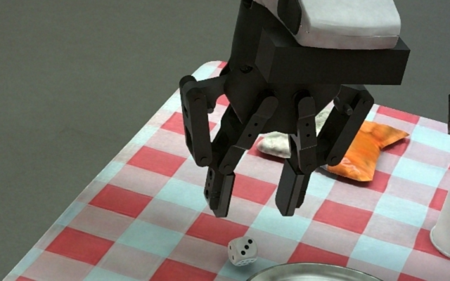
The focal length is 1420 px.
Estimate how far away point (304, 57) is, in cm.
85.7
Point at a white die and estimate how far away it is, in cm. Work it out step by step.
Pixel: (245, 253)
Edge pixels: (228, 254), (257, 247)
Apparent size = √((257 - 228)² + (254 - 247)²) = 30 px
Actual size ≈ 2.3 cm
Depth = focal length × actual size / apparent size = 1420 × 2.3 / 30 = 108.9 cm
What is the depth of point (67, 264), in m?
1.023
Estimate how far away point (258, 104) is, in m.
0.941
